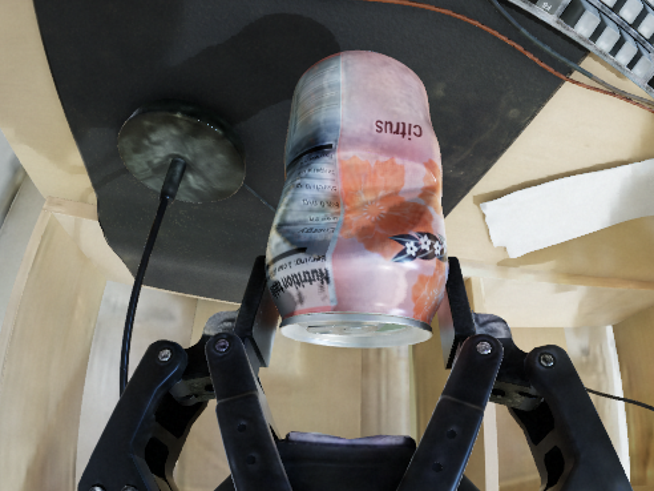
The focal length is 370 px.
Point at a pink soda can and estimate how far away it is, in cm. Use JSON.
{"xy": [364, 216], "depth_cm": 12.2}
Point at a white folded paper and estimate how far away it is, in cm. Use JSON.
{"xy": [544, 220], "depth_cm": 40.9}
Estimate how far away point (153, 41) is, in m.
0.209
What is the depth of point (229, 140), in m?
0.272
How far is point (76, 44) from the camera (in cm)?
19.7
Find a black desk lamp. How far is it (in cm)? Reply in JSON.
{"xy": [176, 149], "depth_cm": 27.6}
